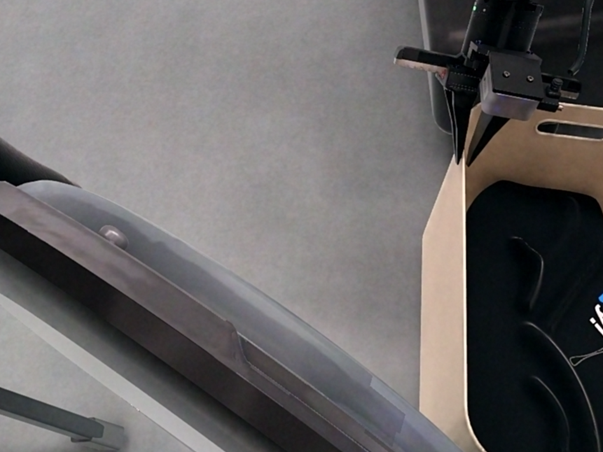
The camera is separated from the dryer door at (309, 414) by 28.8 cm.
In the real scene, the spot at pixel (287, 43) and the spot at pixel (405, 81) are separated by 19.6 cm, point to point.
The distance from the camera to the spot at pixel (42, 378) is 103.9 cm.
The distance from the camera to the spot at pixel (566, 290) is 84.9 cm.
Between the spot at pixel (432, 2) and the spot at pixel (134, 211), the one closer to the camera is the spot at pixel (432, 2).
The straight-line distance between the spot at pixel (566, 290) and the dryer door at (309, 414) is 62.5 cm.
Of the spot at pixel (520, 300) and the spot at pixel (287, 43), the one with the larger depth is the spot at pixel (287, 43).
